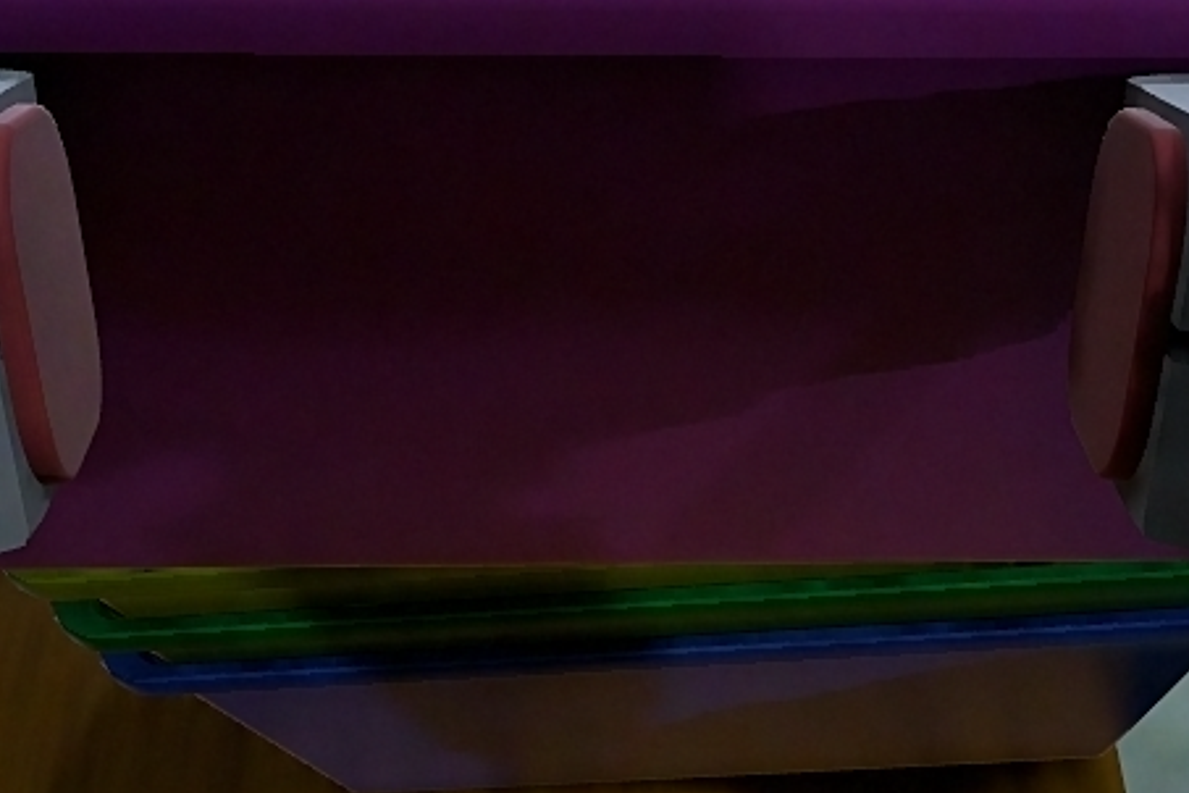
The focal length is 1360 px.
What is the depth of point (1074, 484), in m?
0.228
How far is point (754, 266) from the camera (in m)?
0.172
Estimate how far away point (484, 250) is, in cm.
16.8
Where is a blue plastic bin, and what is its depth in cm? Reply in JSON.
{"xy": [521, 741], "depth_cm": 44.5}
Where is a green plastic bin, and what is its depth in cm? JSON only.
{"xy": [615, 610], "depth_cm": 34.2}
